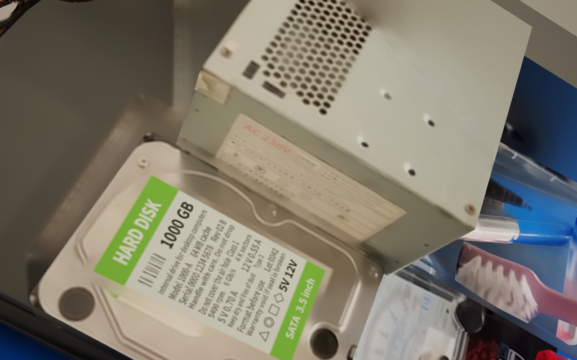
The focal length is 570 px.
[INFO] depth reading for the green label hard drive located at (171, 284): 0.267 meters
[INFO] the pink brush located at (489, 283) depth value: 0.376 meters
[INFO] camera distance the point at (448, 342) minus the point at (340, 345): 0.079 meters
